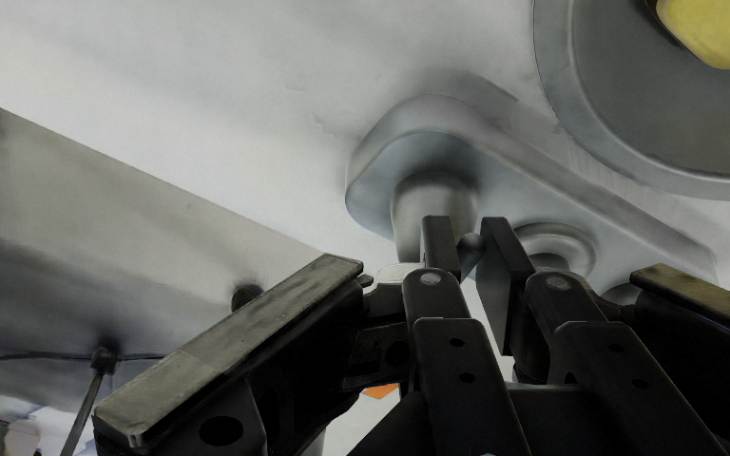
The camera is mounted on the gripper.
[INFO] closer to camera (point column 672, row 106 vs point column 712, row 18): point column 712, row 18
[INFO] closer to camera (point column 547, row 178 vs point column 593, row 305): point column 593, row 305
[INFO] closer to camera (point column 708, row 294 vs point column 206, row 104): point column 708, row 294
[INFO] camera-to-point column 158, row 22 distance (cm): 19
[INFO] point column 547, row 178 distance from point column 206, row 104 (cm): 12
